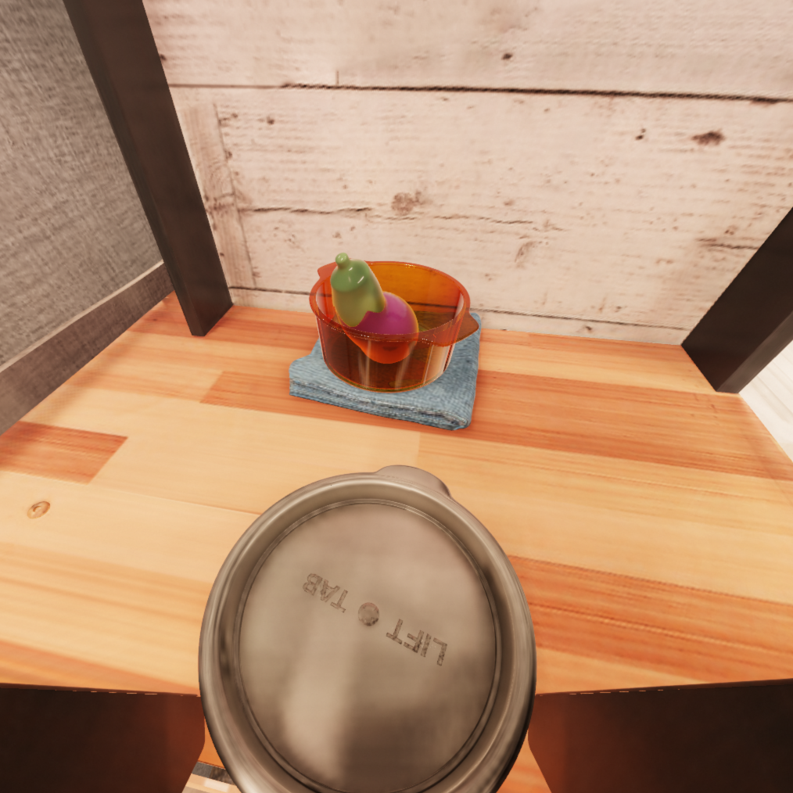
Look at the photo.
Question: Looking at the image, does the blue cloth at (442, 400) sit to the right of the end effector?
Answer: yes

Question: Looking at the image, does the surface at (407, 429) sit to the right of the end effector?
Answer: yes

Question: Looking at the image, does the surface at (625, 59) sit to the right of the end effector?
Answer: yes

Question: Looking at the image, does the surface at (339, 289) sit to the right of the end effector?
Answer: no

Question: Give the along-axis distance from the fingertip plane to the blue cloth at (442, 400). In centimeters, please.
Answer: 10.6

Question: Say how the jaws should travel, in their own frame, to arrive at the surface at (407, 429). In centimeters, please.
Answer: right by 2.2, up by 5.9 and forward by 10.6

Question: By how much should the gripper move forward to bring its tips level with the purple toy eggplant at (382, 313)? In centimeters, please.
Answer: 8.8

